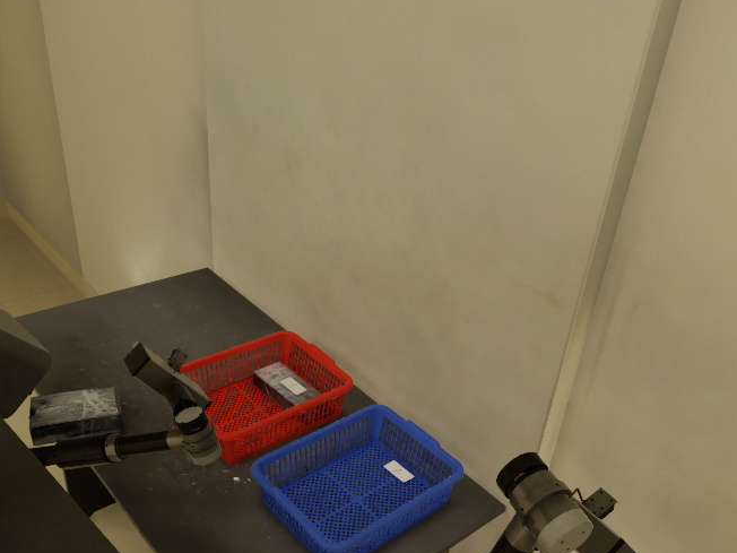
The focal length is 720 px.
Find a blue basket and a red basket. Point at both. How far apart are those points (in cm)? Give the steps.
Blue basket: pixel (430, 442), depth ≈ 146.6 cm
Red basket: pixel (286, 337), depth ≈ 174.8 cm
Offset across the image ≈ 40.6 cm
Depth offset = 174.8 − 146.6 = 28.2 cm
Total distance = √(offset across the image² + depth offset²) = √(40.6² + 28.2²) = 49.4 cm
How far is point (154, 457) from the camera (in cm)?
148.1
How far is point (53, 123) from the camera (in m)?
2.901
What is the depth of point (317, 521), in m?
1.376
